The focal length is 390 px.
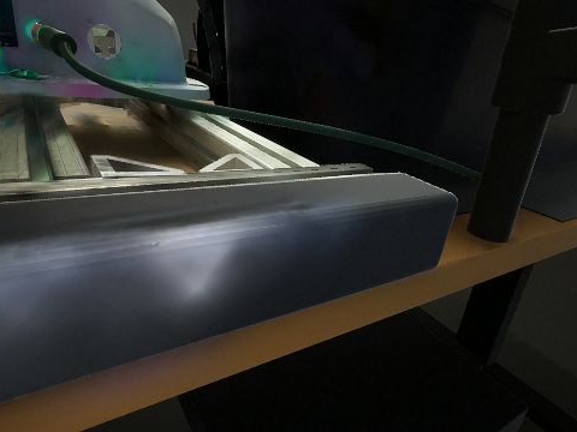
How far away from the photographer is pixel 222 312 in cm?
13.4

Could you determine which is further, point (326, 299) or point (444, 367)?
point (444, 367)

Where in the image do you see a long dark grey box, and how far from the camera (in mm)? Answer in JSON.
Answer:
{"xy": [212, 257], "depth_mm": 122}

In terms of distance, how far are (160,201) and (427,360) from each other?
2.956ft

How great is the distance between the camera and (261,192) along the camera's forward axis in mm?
157

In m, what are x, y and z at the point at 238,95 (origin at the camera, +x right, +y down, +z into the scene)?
(-0.058, -0.144, 0.468)

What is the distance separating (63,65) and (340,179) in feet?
0.750

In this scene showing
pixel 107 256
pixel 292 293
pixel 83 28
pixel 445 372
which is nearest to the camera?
pixel 107 256

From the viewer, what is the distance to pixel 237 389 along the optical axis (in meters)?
0.764

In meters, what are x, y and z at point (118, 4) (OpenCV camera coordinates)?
(-0.125, -0.156, 0.296)

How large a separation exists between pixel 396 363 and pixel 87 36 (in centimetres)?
83.7

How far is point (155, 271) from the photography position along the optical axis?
114mm

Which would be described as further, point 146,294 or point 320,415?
point 320,415

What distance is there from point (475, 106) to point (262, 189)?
0.823 ft

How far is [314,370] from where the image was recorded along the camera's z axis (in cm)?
82.7

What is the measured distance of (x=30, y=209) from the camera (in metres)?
0.120

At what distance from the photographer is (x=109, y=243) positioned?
107 millimetres

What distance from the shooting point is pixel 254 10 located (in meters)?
0.403
